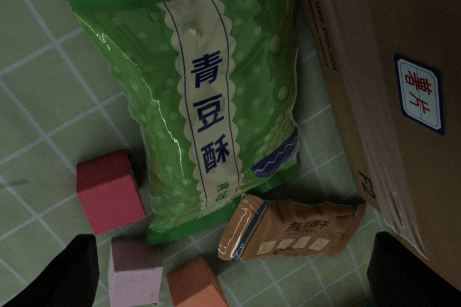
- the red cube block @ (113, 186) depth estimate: 0.247 m
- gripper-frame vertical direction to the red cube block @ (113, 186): Down
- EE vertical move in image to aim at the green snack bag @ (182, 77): Up
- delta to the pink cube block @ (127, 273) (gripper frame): 0.067 m to the left / 0.105 m down / 0.095 m forward
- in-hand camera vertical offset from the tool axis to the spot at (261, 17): 0.073 m up
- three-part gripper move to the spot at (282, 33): 0.029 m to the right / 0.063 m up / 0.093 m forward
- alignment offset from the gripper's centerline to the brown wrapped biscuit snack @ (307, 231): 0.072 m to the right / 0.117 m down
